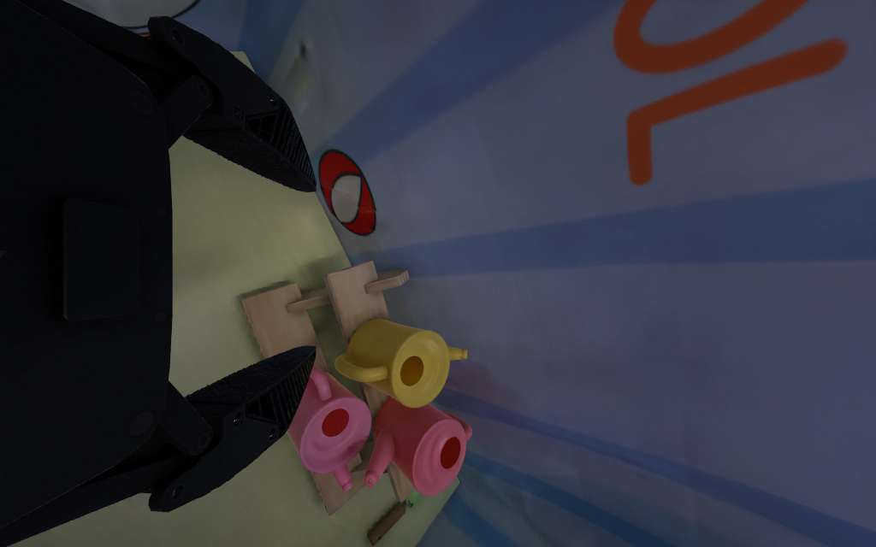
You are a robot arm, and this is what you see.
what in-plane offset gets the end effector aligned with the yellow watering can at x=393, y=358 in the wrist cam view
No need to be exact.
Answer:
1 centimeter right, 10 centimeters down
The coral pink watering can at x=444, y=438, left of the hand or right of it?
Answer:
right
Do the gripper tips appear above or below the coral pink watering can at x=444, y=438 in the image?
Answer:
above
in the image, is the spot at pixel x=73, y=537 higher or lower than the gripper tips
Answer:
lower
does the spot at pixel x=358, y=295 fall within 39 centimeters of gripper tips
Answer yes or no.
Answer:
yes
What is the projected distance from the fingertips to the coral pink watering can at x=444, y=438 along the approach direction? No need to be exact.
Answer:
~20 centimeters
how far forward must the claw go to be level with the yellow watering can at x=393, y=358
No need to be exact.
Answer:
~15 centimeters
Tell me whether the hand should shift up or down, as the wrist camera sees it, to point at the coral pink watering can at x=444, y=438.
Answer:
down
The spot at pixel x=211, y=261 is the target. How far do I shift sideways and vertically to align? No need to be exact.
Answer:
28 centimeters left, 1 centimeter up
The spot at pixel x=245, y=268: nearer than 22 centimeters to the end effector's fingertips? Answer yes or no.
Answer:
no
